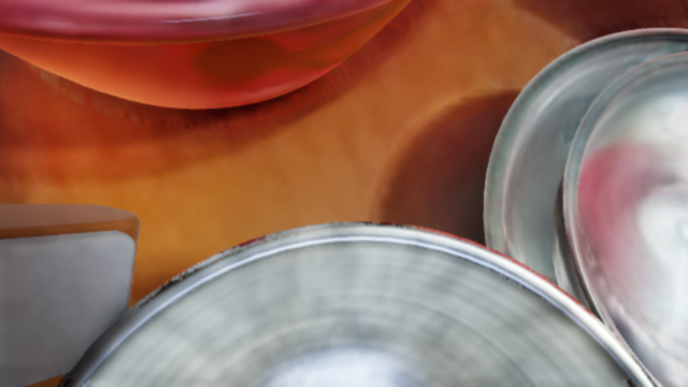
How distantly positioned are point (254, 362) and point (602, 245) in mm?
168

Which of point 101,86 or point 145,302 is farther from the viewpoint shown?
point 101,86

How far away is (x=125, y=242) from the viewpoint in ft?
0.268

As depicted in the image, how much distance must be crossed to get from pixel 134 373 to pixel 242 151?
0.500ft

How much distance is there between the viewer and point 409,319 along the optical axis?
112 mm

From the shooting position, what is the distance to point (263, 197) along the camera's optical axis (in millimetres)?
223

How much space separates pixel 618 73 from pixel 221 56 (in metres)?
0.165

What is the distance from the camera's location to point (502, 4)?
27.8 centimetres

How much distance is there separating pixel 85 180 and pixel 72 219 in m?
0.156

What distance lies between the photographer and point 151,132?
229 millimetres

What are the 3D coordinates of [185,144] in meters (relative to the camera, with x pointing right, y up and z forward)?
(-0.075, 0.023, 0.229)

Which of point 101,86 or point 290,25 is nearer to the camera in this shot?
point 290,25

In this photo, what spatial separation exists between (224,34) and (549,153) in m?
0.155

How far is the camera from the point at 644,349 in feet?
0.636

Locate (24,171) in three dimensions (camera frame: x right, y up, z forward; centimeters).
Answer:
(-14.2, 1.0, 21.7)

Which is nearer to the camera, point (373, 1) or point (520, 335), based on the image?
point (520, 335)

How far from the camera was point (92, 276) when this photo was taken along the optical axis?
0.078m

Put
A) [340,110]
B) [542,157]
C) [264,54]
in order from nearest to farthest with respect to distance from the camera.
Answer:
[264,54]
[542,157]
[340,110]

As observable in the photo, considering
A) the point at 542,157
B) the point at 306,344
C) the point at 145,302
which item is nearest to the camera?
the point at 145,302

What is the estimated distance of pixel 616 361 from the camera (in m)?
0.086

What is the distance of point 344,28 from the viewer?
0.162 m

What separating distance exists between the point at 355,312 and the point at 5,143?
0.196m

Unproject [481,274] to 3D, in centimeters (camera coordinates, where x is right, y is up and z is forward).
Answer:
(2.6, -1.5, 9.1)
